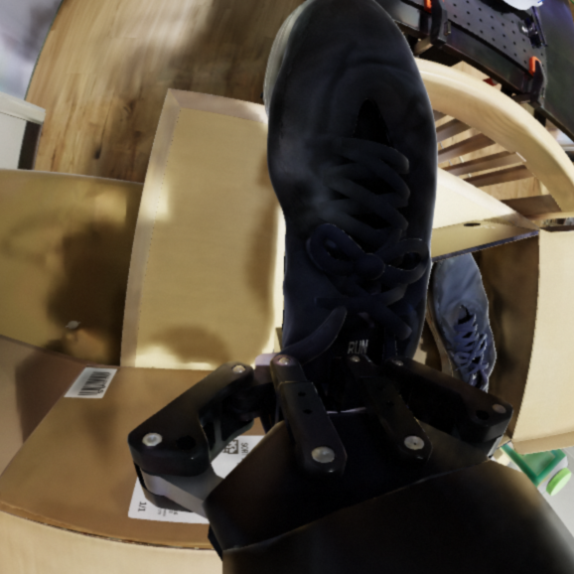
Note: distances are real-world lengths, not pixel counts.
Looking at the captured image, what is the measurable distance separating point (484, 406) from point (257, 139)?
0.343 m

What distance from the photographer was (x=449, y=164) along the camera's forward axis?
116.8 cm

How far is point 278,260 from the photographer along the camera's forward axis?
1.253ft

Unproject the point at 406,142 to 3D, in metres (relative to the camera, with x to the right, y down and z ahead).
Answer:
(0.059, -0.071, 0.138)

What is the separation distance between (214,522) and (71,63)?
1.485m

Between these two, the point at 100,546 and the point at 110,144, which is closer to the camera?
the point at 100,546

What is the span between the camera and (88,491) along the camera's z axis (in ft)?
0.587

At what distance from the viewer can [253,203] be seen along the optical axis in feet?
1.182

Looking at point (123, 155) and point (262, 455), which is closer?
point (262, 455)

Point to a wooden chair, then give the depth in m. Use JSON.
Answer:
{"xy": [520, 140], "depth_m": 0.305}

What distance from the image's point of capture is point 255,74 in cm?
98.2

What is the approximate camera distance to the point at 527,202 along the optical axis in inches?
17.82

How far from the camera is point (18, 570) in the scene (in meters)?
0.104

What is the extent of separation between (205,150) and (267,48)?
0.965 m

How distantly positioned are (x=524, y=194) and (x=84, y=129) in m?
1.987

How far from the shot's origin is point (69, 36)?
2.600 ft

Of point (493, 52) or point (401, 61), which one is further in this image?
point (493, 52)

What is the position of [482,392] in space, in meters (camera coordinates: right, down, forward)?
(0.076, 0.039, 0.101)
